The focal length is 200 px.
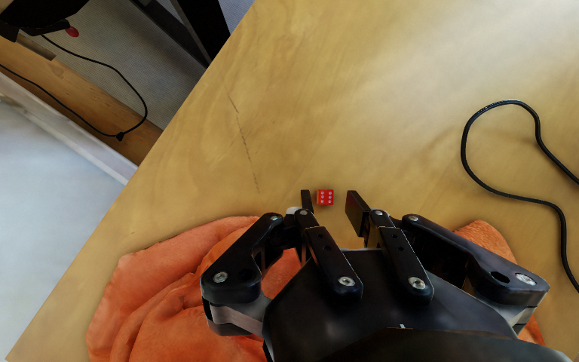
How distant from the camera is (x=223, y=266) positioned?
0.265 feet

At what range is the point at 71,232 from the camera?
0.45m

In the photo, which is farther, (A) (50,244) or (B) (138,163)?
(B) (138,163)

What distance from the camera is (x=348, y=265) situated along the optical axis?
77 mm

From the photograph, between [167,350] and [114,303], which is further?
[114,303]

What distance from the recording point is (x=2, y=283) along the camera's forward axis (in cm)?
29.4

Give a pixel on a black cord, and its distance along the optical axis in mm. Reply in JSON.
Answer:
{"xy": [538, 136], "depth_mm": 197}

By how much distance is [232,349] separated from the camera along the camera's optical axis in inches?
4.91

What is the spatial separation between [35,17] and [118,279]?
0.42 metres

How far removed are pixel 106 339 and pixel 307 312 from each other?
22.8 cm

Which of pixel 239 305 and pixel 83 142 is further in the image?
pixel 83 142

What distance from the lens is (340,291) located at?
6.6cm

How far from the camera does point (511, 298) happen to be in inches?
2.89

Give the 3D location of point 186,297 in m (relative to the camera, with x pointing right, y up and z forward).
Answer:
(-0.085, -0.096, 0.160)

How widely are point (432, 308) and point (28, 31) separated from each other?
0.67 meters

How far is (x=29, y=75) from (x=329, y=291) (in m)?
1.70

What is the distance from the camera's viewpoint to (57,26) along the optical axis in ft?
1.25

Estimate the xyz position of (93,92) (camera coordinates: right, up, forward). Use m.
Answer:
(-0.980, 0.444, 0.977)
